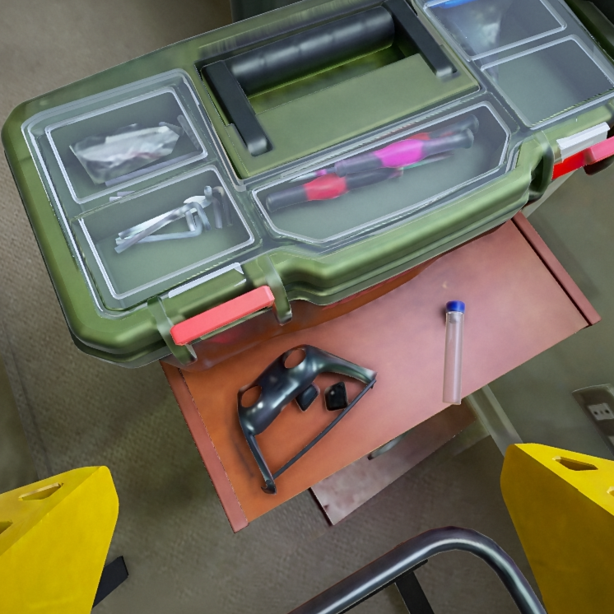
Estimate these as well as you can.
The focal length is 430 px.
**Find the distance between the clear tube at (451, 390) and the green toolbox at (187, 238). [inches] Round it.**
11 inches

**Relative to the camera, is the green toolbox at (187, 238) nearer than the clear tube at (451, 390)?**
yes

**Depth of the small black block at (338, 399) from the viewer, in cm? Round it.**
40 centimeters

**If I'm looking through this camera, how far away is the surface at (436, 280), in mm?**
447 millimeters

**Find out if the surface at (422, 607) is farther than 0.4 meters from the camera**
yes

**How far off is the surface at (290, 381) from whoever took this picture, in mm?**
391 millimeters

